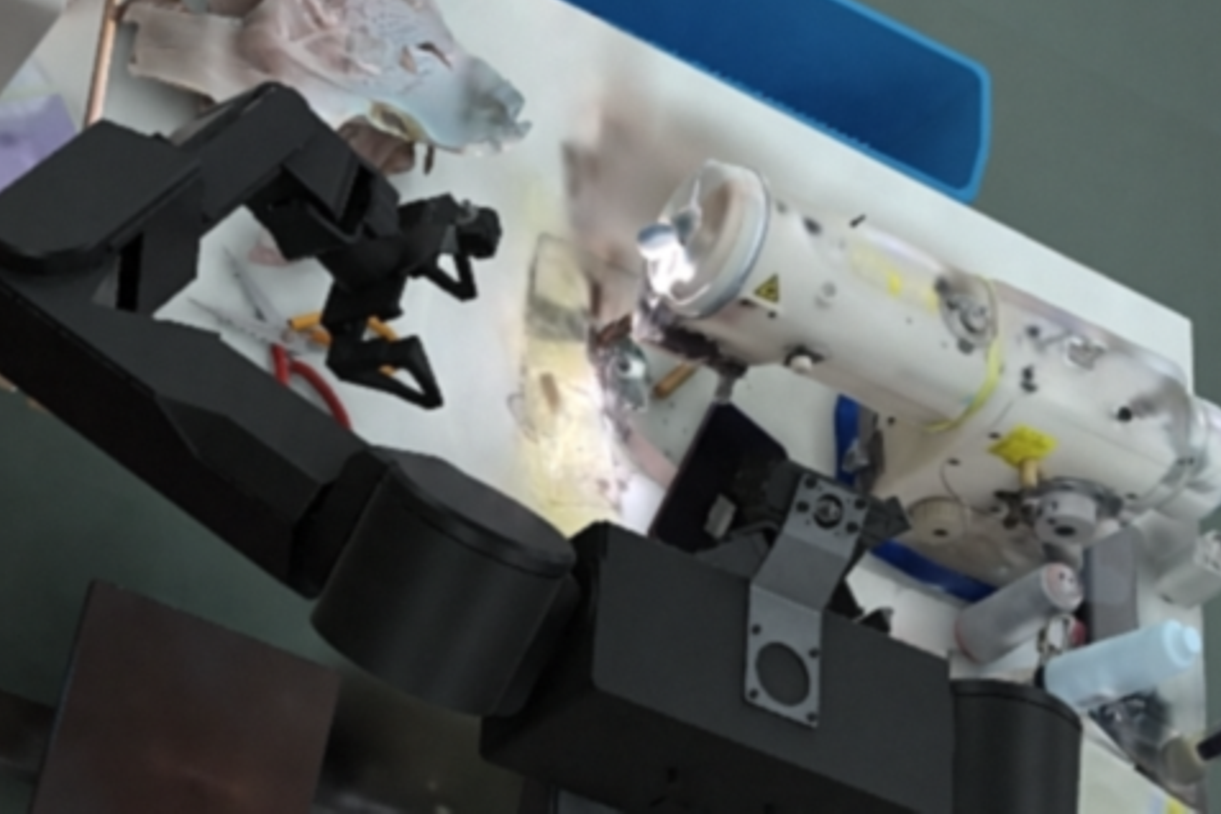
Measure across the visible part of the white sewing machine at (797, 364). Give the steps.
Physical size ≈ 51.9 cm
Endpoints: (537, 254), (1146, 513)
Size in pixels = √((1146 − 537)² + (513 − 254)²) = 662 px
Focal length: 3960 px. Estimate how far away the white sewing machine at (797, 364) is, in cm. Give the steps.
Depth = focal length × physical size ÷ size in pixels = 3960 × 51.9 ÷ 662 = 310.5 cm
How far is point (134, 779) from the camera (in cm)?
345.0
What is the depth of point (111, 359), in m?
2.352
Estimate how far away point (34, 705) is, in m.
3.460
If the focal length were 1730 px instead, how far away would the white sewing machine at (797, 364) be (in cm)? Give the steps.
Depth = focal length × physical size ÷ size in pixels = 1730 × 51.9 ÷ 662 = 135.6 cm
